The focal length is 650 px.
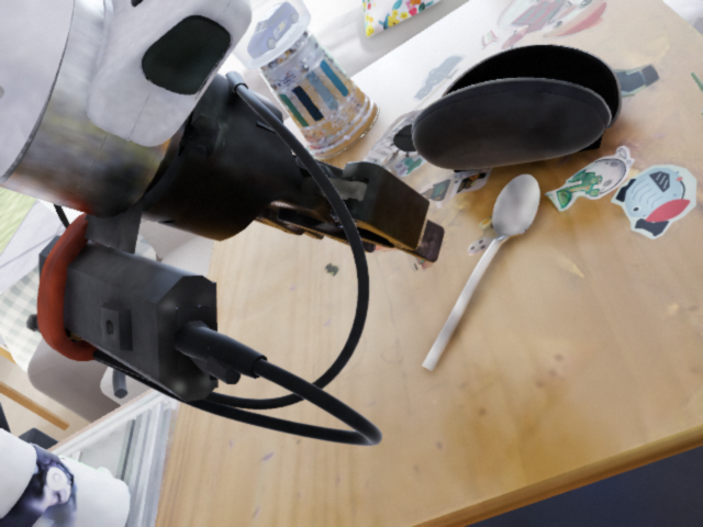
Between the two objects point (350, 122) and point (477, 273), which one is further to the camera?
point (350, 122)

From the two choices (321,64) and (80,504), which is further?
(80,504)

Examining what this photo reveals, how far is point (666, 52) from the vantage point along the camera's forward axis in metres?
0.503

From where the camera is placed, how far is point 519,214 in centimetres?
47.5

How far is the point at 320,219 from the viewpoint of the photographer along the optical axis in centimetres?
33.7

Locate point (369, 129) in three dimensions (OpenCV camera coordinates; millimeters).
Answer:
(20, -145, 703)

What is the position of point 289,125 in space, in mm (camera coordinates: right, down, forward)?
(-81, -179, 847)

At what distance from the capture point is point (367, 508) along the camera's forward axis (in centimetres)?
38.9

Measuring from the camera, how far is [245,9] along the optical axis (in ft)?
0.744

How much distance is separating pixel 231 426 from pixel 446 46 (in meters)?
0.475

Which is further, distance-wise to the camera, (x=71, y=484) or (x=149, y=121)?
(x=71, y=484)

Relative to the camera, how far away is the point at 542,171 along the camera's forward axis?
0.496 m

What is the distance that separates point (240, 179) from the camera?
0.937 feet

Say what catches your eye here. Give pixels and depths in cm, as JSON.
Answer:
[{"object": "silver spoon", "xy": [514, 205], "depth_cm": 47.9}, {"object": "container", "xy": [330, 121], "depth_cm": 69.0}, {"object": "black oval case", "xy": [570, 91], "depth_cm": 43.9}]

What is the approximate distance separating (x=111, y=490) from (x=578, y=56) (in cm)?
77.5

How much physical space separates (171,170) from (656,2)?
472 millimetres

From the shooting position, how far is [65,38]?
227 mm

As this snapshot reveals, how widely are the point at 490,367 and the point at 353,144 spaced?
36.5 centimetres
